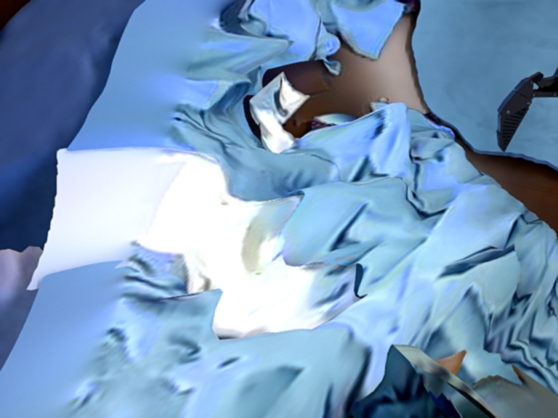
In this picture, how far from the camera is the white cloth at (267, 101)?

236cm

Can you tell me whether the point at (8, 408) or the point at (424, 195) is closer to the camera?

The point at (8, 408)

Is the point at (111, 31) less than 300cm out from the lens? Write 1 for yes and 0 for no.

1

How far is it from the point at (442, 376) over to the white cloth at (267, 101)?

66cm

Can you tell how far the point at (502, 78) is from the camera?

241cm

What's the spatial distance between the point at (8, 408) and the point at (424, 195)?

64cm

